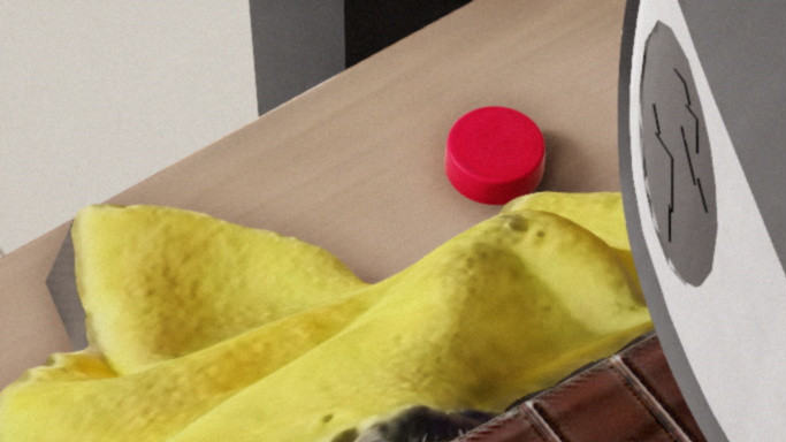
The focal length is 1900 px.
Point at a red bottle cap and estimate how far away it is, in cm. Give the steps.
Pixel: (483, 173)
Endpoints: (445, 155), (545, 155)
Size in the image = 545 - 445 = 100 px
Real size ~ 2.9 cm
Depth = focal length * real size / size in the image = 1900 * 2.9 / 100 = 55.1 cm
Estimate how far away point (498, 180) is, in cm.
54.8
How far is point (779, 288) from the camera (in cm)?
20.3
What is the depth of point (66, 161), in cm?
169.2
